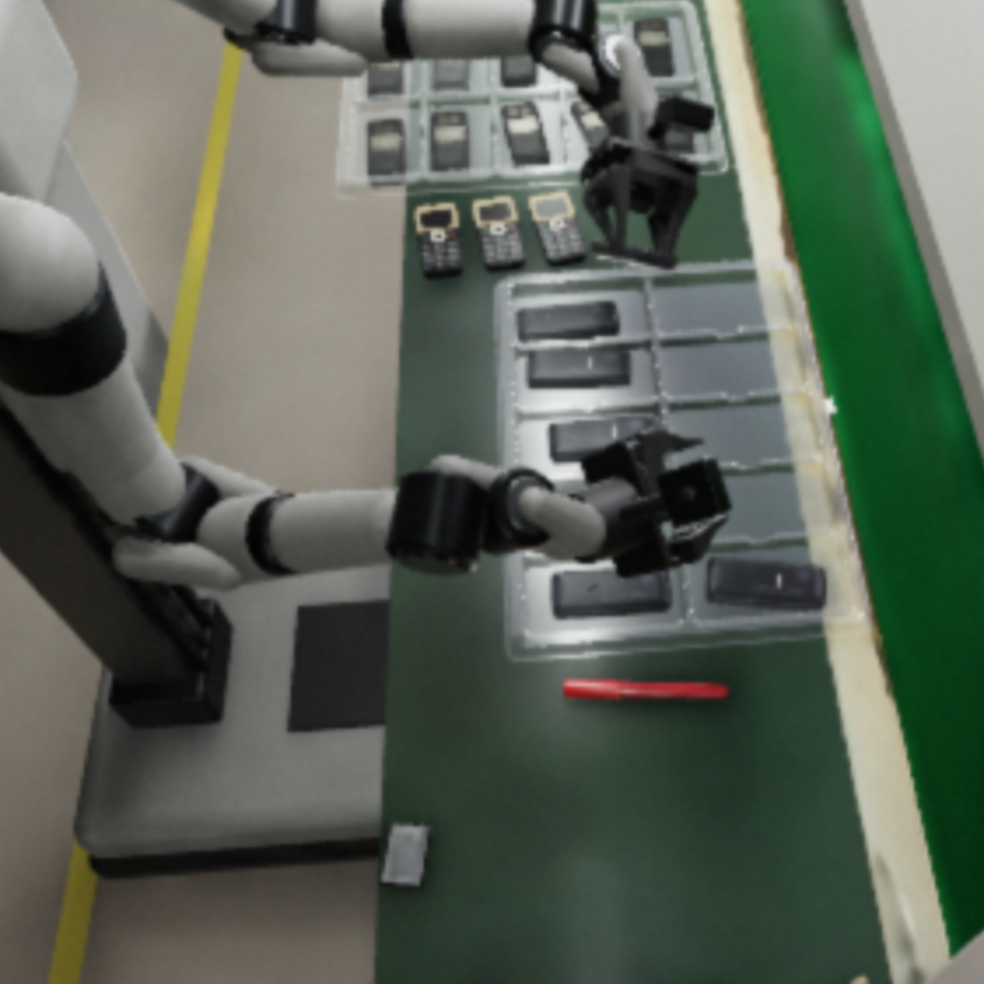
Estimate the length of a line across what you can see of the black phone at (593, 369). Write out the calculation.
Physical span ≈ 11.0 cm
Edge pixels: (526, 369), (632, 369)
Apparent span = 632 - 526 = 106 px
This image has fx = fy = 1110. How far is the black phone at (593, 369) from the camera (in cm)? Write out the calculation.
Distance = focal length * physical span / apparent span = 1110 * 11.0 / 106 = 115.2 cm
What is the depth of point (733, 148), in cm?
134.0
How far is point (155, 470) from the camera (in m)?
0.843
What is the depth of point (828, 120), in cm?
137.3
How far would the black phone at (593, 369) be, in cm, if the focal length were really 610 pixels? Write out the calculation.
Distance = focal length * physical span / apparent span = 610 * 11.0 / 106 = 63.3 cm
